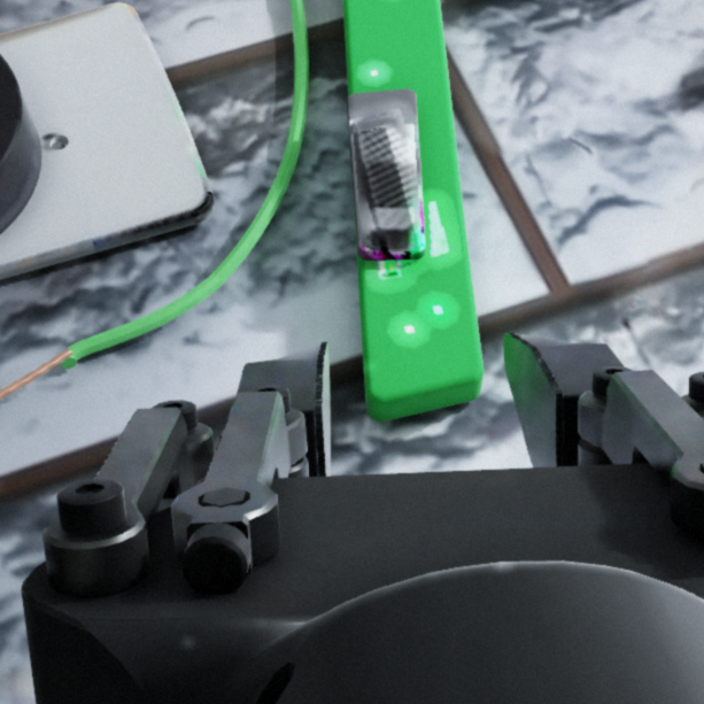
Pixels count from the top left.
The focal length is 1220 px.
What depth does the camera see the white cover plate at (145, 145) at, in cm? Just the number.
28
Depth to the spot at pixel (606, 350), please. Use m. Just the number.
0.20
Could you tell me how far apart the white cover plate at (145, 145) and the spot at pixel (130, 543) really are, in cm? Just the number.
18
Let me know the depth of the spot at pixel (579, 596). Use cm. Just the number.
9
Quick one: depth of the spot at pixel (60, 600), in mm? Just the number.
118
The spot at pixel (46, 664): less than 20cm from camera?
yep
